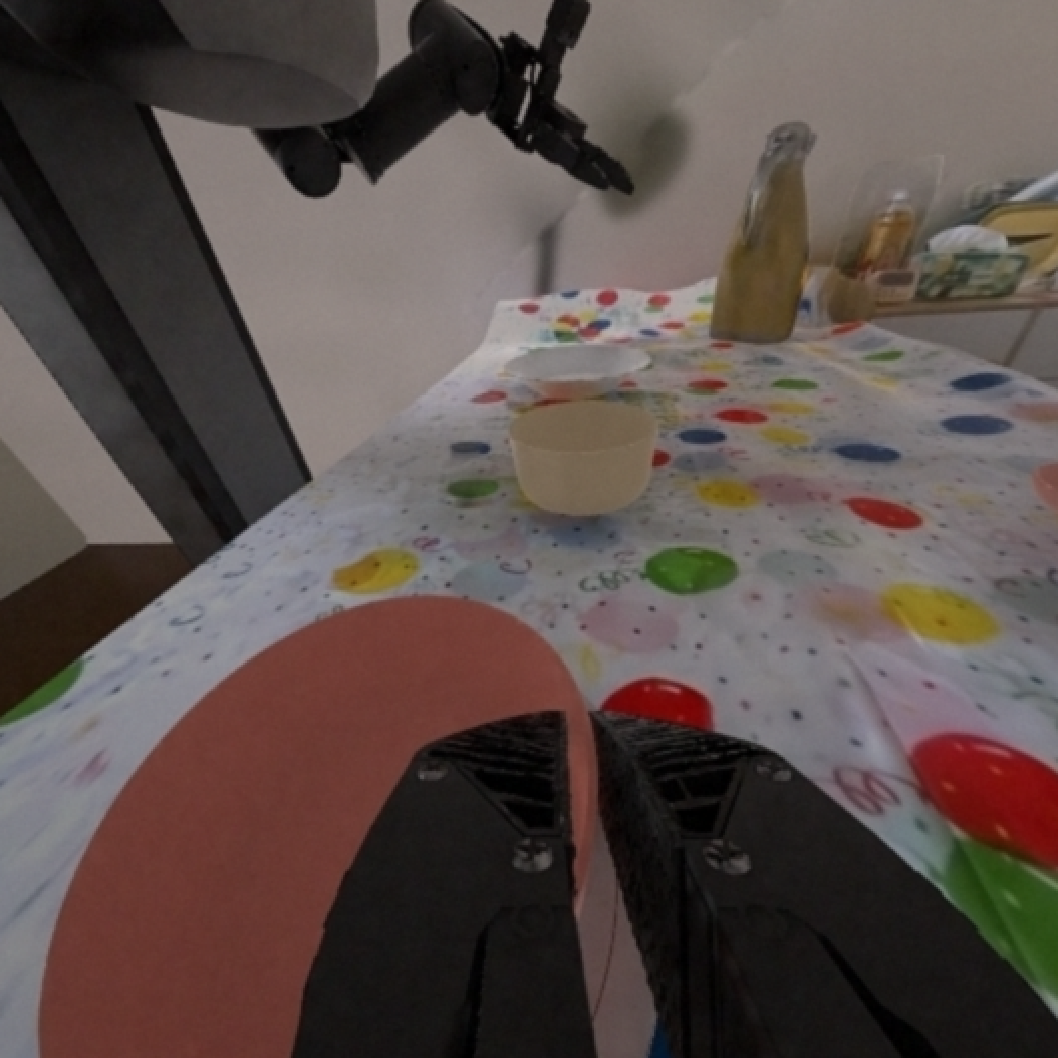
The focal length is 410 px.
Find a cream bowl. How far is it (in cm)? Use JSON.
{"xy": [597, 476], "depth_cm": 26.2}
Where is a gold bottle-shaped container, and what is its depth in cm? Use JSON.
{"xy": [781, 251], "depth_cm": 60.9}
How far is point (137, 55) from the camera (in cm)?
22.2
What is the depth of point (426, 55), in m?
0.54
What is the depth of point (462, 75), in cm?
53.9
